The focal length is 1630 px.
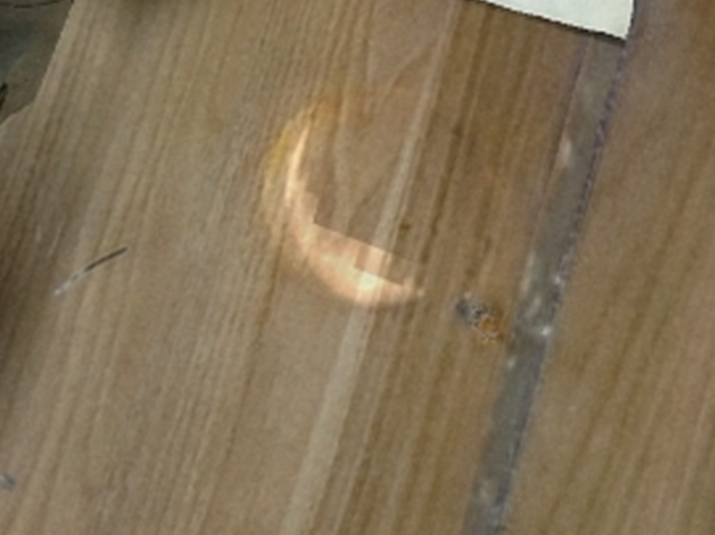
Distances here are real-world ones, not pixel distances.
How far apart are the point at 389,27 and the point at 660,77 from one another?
0.136 m

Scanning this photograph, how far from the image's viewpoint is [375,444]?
72.2 centimetres

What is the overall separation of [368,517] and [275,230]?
0.438ft

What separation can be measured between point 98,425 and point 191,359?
0.050 m

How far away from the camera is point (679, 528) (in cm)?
75.8

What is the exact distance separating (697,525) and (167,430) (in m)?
0.250

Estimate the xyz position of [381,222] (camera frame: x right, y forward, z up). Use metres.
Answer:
(0.010, 0.745, 0.020)

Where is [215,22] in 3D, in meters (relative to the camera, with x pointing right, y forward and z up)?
(-0.064, 0.741, 0.111)

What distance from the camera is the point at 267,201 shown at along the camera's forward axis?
0.731 meters

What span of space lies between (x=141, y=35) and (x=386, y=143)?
0.122 m

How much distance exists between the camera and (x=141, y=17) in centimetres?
73.1

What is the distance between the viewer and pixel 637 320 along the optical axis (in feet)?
2.540

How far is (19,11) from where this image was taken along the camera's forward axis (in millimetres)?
518

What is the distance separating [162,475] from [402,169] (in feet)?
0.591

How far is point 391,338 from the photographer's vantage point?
0.735 metres

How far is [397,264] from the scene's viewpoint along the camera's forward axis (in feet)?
2.438

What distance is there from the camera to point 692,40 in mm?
815

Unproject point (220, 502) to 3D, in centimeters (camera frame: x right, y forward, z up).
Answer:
(-5.8, 69.4, -10.1)
